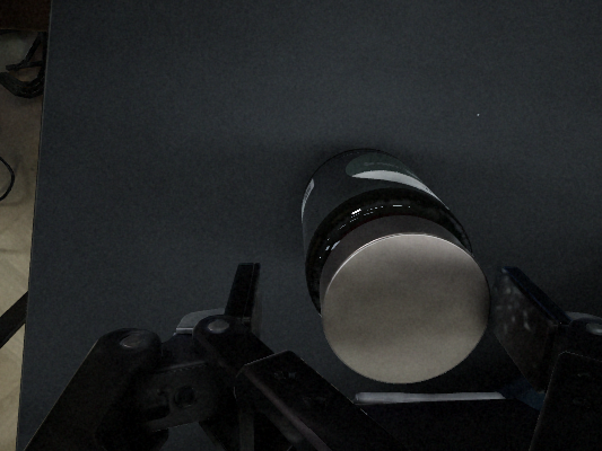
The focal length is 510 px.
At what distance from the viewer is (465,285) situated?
0.160 m

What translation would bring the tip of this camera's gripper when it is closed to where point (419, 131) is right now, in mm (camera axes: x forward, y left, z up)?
(87, -36, 67)

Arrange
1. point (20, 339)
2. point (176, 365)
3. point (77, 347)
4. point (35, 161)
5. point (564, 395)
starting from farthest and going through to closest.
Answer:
point (20, 339) > point (35, 161) > point (77, 347) > point (176, 365) > point (564, 395)

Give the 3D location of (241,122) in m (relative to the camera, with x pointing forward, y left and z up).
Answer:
(0.258, 0.030, 0.052)

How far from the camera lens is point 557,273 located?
0.948 ft

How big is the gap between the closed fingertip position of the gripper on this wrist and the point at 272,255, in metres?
0.115

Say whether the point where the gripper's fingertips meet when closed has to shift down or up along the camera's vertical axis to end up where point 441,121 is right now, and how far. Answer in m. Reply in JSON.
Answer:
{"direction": "up", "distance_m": 0.072}

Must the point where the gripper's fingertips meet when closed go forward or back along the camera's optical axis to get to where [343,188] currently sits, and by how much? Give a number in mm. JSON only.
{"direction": "forward", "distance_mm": 28}

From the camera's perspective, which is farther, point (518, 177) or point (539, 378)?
point (518, 177)

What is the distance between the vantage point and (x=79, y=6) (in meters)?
0.239

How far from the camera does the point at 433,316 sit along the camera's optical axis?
163mm

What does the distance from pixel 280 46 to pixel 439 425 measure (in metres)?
0.200

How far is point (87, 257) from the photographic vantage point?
0.280 meters

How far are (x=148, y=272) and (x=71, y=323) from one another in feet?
0.185

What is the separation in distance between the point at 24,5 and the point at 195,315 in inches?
17.62

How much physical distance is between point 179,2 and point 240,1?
2.8cm

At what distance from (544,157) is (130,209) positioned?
0.720 feet

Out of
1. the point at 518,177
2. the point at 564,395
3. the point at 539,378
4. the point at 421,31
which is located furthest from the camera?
the point at 518,177

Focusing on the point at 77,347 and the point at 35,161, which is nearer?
the point at 77,347

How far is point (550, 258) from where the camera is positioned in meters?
0.286

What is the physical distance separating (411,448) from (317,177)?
173mm

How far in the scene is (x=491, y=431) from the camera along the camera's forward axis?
9.0 centimetres

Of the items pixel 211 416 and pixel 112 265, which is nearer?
pixel 211 416

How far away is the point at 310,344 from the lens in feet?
0.988

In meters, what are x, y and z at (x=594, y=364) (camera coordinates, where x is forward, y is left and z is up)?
(0.098, -0.057, -0.027)

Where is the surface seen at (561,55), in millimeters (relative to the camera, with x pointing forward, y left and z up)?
(250, -128, 83)

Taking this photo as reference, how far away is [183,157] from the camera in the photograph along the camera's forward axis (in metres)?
0.263
